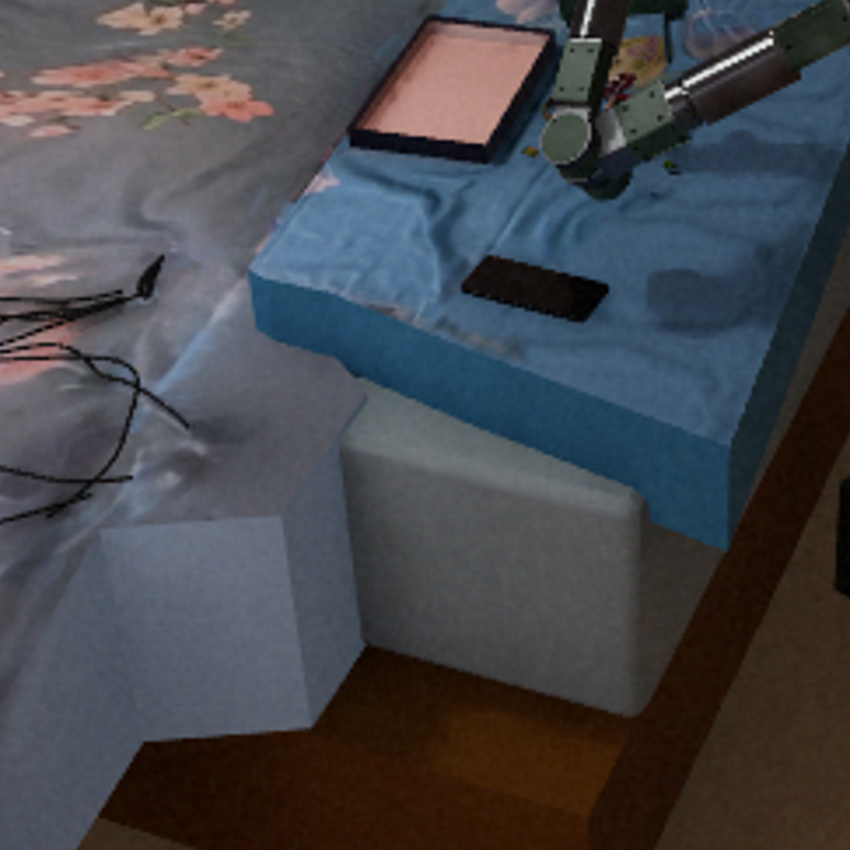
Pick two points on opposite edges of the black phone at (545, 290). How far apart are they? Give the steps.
Real span ≈ 15.9 cm
Endpoints: (472, 272), (597, 304)
Apparent span = √((597 - 472)² + (304 - 272)²) = 129 px
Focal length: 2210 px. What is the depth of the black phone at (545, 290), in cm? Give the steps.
Depth = focal length × real span / apparent span = 2210 × 15.9 / 129 = 272.4 cm
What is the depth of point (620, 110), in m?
2.46
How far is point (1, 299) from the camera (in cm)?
271.2
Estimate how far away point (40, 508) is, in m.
2.41
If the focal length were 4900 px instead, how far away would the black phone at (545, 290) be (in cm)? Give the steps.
Depth = focal length × real span / apparent span = 4900 × 15.9 / 129 = 604.0 cm
